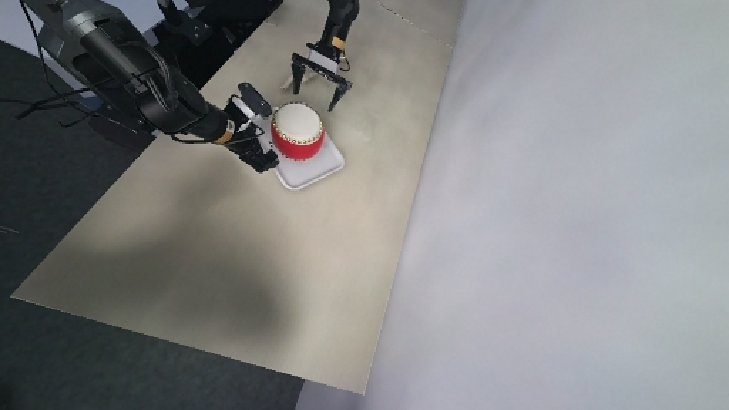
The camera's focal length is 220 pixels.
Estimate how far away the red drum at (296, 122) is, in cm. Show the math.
Real span: about 14.6 cm
Edges: (296, 102), (296, 160)
Apparent span = 160 - 102 = 58 px
Distance = focal length * real span / apparent span = 220 * 14.6 / 58 = 55.4 cm
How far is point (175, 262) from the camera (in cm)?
46.9
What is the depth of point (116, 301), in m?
0.422
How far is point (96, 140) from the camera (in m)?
1.139
